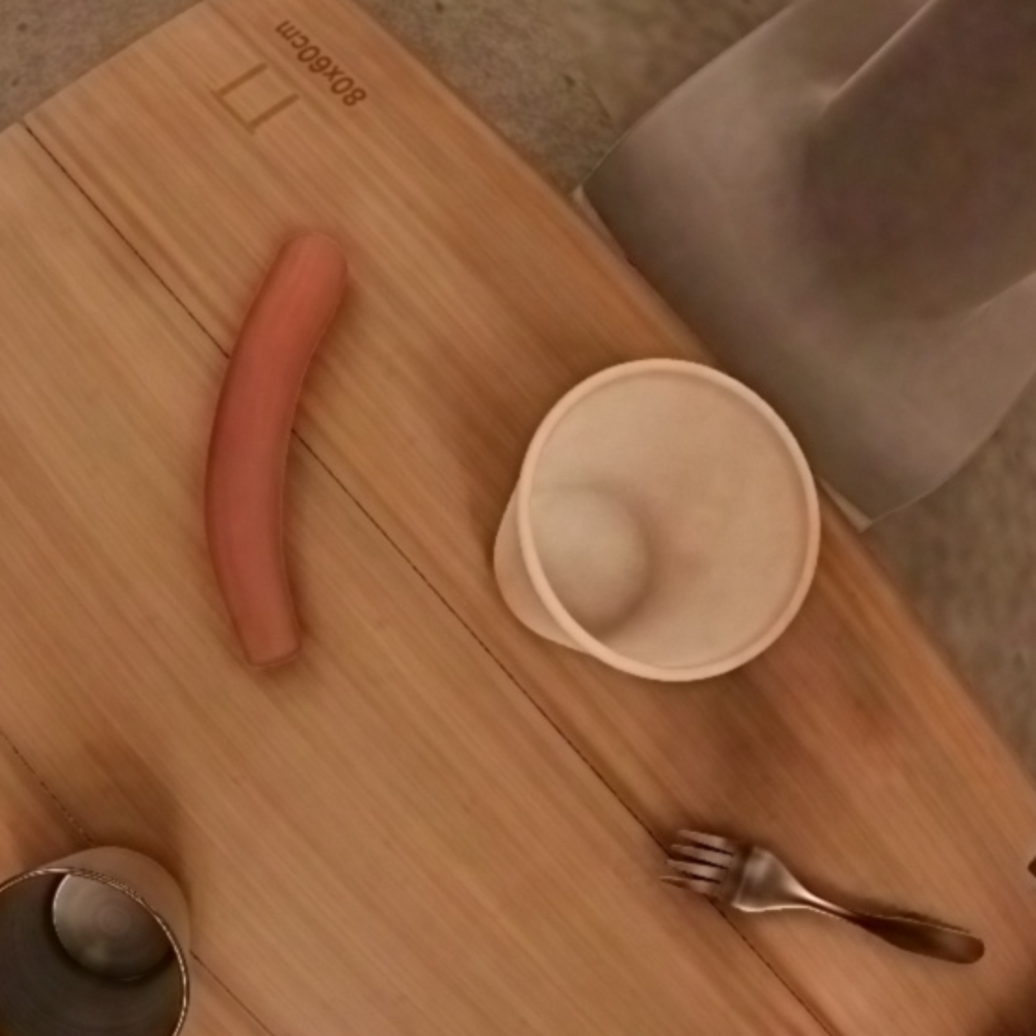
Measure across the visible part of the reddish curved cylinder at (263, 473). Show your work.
Real size ≈ 14.4 cm
Endpoints: (242, 651), (293, 236)
Apparent size = √((293 − 242)² + (651 − 236)²) = 418 px
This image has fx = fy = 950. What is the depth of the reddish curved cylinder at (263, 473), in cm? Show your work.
Distance from the camera = focal length × real size / apparent size = 950 × 14.4 / 418 = 32.7 cm
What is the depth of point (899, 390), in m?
0.60
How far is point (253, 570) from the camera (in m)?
0.30
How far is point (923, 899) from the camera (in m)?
0.33
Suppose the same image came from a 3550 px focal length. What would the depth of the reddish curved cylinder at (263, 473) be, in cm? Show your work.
Distance from the camera = focal length × real size / apparent size = 3550 × 14.4 / 418 = 122.3 cm
